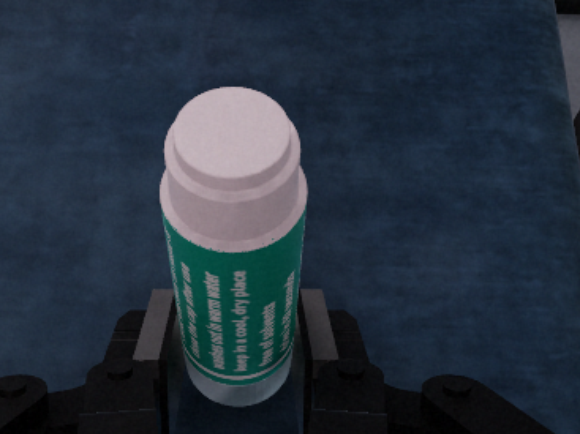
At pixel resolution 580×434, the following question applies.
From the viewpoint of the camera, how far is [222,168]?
0.431ft

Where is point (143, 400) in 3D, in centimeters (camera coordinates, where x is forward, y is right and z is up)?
(14.7, -2.5, -3.2)

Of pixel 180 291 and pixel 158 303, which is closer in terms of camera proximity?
pixel 180 291

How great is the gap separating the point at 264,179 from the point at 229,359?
57 mm

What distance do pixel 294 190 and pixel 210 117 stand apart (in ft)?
0.06

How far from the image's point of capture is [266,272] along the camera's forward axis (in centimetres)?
15.1

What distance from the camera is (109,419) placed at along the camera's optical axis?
13.2 centimetres

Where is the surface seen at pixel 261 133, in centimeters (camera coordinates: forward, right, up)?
(13.6, -0.5, 1.3)

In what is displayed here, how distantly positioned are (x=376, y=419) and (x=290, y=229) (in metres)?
0.03

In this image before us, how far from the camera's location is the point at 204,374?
189 mm

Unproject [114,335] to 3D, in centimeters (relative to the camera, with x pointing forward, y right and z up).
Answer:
(18.1, -3.8, -2.5)

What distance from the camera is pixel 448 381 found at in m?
0.15

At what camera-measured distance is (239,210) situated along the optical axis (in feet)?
0.44

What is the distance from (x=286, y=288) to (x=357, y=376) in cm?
2.1

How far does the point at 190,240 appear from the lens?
143 millimetres

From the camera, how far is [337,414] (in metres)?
0.14

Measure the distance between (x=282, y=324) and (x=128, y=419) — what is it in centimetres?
4.8

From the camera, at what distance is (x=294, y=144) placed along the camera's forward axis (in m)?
0.14
